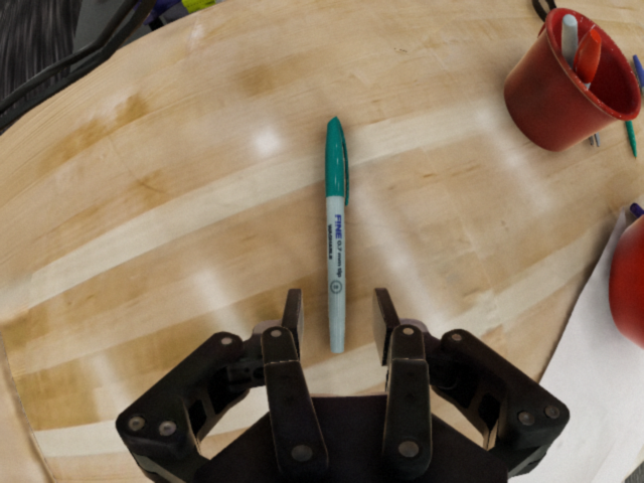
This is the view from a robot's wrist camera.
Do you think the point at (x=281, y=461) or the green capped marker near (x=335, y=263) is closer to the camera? The point at (x=281, y=461)
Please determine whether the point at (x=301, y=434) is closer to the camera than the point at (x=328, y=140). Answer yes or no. Yes
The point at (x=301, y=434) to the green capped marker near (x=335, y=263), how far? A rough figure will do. Around 12 cm
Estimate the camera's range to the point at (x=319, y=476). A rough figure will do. Around 6 cm
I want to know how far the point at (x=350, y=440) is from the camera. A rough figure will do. Around 7 cm
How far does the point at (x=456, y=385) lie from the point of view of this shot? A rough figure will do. Around 11 cm
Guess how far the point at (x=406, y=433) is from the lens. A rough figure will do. Around 7 cm
